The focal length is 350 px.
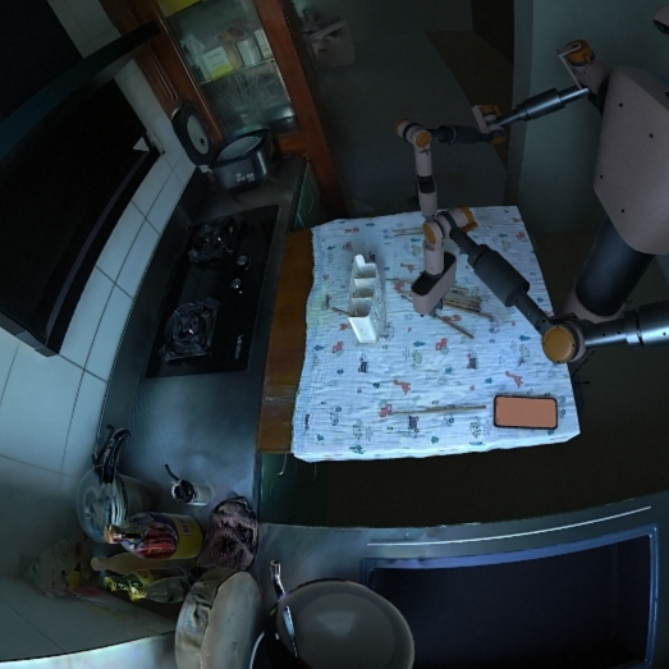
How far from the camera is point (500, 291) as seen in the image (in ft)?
1.774

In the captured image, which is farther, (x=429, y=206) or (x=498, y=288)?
(x=429, y=206)

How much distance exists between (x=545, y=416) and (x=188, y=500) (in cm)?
90.7

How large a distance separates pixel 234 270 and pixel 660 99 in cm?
130.8

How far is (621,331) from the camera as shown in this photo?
401mm

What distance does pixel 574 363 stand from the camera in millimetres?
1037

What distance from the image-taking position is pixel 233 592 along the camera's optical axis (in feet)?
1.859

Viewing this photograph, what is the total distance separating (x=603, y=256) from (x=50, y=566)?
1.565m

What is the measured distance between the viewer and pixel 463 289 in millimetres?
944

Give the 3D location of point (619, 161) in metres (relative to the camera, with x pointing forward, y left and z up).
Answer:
(0.469, -0.538, 0.352)

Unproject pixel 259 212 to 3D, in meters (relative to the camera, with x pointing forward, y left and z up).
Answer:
(1.395, 0.316, 0.506)

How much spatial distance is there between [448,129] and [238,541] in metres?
1.207

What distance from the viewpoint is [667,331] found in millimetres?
326

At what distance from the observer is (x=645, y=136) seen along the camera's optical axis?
0.364 metres

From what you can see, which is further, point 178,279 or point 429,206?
point 178,279

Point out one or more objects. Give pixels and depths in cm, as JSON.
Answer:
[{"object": "white utensil holder", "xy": [367, 305], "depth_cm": 89.8}, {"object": "wok", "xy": [322, 651], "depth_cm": 57.7}, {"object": "round chopping block", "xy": [210, 629], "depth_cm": 45.6}, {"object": "smartphone", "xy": [514, 415], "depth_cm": 74.3}, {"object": "rag", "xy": [230, 522], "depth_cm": 79.8}, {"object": "rice cooker", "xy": [227, 165], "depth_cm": 135.4}]

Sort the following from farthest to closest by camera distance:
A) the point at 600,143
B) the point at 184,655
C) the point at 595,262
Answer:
the point at 595,262
the point at 600,143
the point at 184,655

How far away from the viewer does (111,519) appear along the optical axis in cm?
71.1
